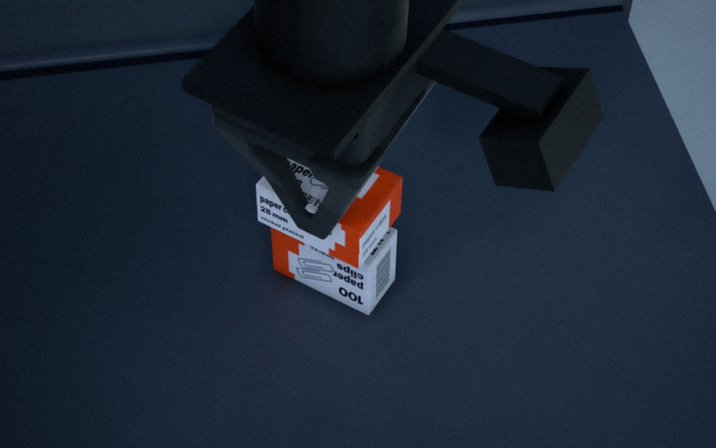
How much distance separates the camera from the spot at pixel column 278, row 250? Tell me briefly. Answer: About 0.603 m.
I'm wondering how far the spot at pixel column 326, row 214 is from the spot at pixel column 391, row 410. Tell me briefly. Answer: Around 0.093 m, point to point.
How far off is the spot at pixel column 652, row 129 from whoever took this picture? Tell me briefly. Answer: About 0.677 m.
